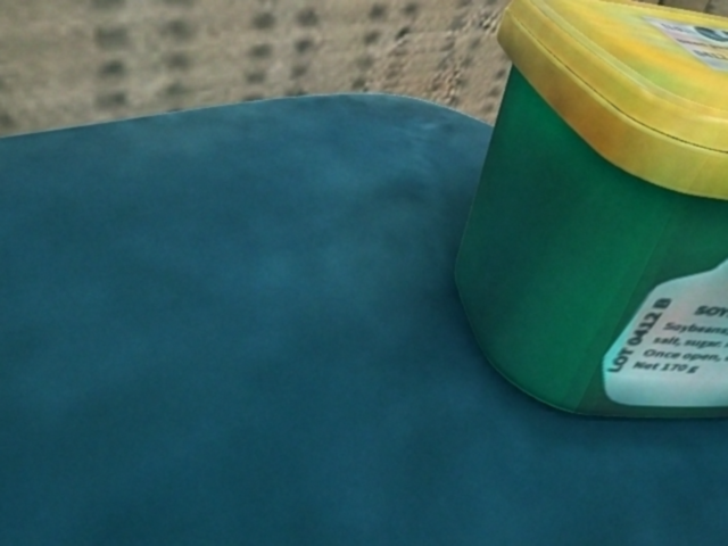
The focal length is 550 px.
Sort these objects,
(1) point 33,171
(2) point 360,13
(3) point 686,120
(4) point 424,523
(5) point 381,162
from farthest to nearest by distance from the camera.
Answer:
(2) point 360,13
(5) point 381,162
(1) point 33,171
(4) point 424,523
(3) point 686,120

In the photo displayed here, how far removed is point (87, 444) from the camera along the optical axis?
3.71 inches

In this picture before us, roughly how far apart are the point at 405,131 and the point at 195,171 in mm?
83

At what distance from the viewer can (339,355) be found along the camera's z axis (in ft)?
0.39

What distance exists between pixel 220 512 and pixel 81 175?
0.10m

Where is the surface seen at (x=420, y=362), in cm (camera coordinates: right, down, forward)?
(1.3, 2.0, 12.4)

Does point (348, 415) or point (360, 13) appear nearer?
point (348, 415)

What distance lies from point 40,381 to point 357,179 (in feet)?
0.35

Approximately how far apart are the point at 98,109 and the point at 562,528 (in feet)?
0.67

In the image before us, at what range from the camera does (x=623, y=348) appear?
0.341 ft

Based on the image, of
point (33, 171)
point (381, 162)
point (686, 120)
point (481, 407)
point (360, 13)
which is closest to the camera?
point (686, 120)

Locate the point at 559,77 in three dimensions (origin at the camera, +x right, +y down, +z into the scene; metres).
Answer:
(0.032, -0.032, 0.091)

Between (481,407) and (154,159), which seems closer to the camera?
(481,407)

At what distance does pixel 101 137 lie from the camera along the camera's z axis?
162 millimetres

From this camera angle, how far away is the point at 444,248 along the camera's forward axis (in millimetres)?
157

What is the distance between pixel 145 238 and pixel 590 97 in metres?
0.10

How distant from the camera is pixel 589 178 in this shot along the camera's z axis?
9.0 centimetres

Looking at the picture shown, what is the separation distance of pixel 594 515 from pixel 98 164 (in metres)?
0.15

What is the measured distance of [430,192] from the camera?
0.583ft

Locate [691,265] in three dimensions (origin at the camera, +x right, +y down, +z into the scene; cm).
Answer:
(5.4, -0.1, 9.1)

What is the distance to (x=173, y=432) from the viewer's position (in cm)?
9.9

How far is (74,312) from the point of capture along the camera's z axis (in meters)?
0.11

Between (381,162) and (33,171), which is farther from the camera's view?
(381,162)
